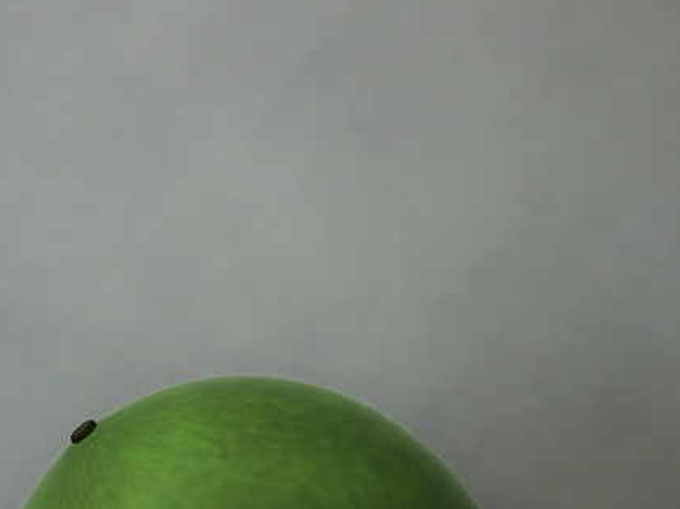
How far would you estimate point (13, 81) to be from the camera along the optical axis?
186 mm

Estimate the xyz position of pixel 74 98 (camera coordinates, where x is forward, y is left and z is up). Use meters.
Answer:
(0.187, 0.041, 0.024)

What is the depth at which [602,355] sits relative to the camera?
200 millimetres

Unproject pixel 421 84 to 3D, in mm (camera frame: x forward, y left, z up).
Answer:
(189, -13, 26)

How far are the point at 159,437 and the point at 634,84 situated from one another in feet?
0.34

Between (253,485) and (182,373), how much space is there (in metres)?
0.08

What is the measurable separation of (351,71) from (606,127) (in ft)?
0.13

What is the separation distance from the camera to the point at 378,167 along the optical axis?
191mm

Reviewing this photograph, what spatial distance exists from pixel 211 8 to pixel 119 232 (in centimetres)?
3.8

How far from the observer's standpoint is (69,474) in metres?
0.12

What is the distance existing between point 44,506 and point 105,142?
0.08m

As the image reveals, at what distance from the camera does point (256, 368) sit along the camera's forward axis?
0.650 ft

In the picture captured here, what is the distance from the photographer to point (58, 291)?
19.4 cm

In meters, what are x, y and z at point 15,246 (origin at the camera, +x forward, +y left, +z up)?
(0.192, 0.051, 0.001)

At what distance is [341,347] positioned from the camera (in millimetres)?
198

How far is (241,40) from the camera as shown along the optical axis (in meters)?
0.19

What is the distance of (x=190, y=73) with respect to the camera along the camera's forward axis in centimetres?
18.7

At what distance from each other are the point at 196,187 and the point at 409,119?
35 mm
